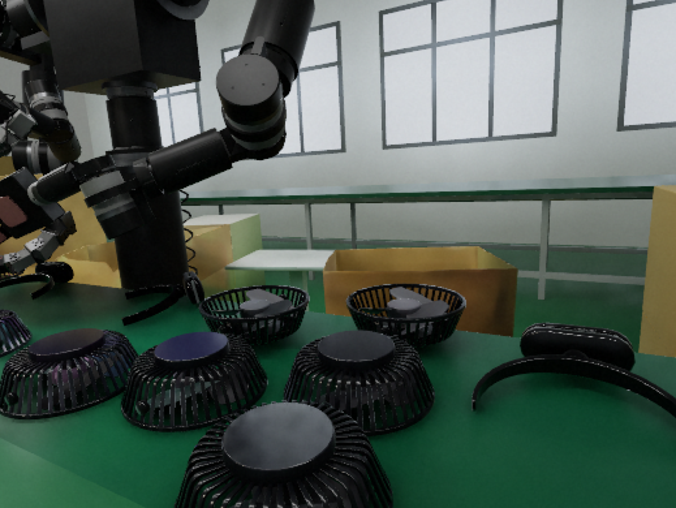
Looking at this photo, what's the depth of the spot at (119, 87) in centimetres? 95.4 cm
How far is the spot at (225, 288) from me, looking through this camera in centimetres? 236.1 cm
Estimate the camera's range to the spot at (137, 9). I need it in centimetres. 84.8 cm
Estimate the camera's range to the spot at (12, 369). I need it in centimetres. 41.3 cm
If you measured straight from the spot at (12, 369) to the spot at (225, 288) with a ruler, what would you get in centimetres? 197.2 cm
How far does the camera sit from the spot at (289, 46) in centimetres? 71.7 cm
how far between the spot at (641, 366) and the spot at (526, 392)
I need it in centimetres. 14.0 cm
